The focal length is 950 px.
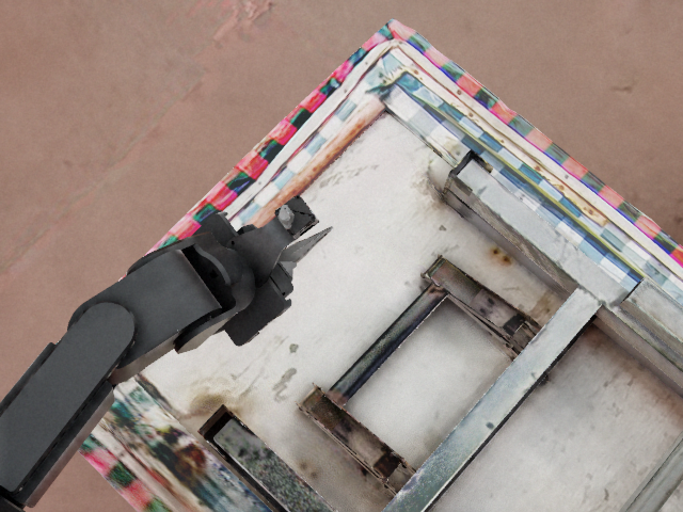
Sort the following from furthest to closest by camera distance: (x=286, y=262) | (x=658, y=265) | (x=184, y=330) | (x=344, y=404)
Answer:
(x=658, y=265)
(x=344, y=404)
(x=286, y=262)
(x=184, y=330)

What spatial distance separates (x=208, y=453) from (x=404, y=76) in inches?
18.03

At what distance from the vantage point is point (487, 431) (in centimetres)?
88.9

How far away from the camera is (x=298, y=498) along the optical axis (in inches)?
33.90

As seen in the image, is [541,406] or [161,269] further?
[541,406]

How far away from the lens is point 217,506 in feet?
3.00

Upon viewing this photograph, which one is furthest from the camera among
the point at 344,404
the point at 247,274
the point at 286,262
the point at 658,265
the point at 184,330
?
the point at 658,265

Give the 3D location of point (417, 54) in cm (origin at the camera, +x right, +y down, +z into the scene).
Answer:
(8.5, -22.5, 106.3)

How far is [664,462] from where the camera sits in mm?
849

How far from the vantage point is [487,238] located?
3.313 ft

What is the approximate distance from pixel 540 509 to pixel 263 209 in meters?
0.41

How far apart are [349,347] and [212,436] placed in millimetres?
166

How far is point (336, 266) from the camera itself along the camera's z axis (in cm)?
99.4

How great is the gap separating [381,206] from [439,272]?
9.8 centimetres

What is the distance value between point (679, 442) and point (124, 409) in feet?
1.72

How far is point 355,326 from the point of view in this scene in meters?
0.98

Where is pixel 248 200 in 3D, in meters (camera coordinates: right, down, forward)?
(-0.099, -0.059, 1.004)

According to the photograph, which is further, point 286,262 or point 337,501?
point 337,501

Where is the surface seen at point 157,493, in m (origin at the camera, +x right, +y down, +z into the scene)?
(-0.177, 0.228, 0.914)

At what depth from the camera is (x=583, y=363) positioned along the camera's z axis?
97.2cm

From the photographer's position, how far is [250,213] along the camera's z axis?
3.288 feet

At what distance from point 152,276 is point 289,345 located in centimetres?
27.7
